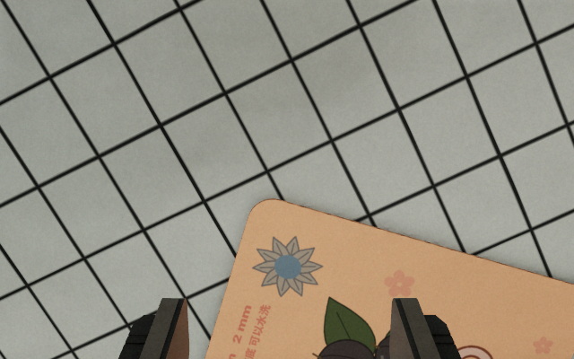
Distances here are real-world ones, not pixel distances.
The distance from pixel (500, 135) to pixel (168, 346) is 24 centimetres.
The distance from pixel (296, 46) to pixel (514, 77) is 11 centimetres.
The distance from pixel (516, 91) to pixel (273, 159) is 13 centimetres.
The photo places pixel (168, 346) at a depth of 17 centimetres.
